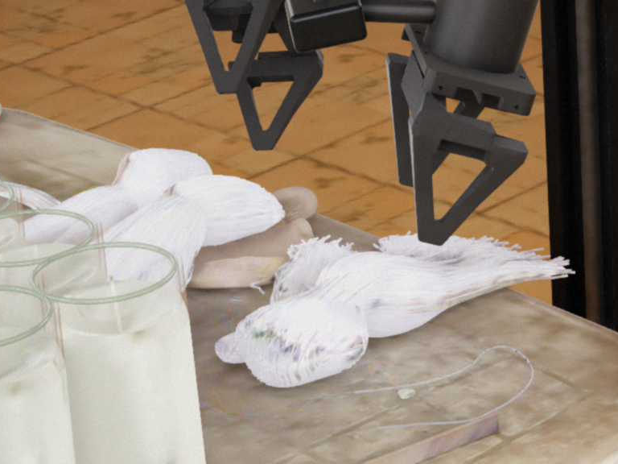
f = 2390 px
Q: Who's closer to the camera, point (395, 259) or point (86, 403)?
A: Point (86, 403).
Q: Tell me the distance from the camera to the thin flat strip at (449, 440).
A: 1.37 m.
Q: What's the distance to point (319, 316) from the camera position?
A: 1.45 m.
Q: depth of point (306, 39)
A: 1.34 m.
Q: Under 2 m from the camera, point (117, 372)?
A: Yep.
